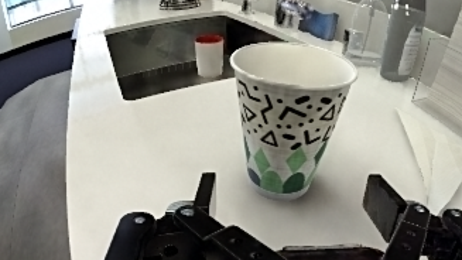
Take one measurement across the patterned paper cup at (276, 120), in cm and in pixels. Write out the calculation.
True size ≈ 7.2 cm
Edge pixels: (241, 126), (341, 111)
Apparent size = √((341 − 241)² + (126 − 111)²) = 101 px
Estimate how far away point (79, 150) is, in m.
0.298
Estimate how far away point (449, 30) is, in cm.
37.4
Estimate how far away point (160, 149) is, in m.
0.298
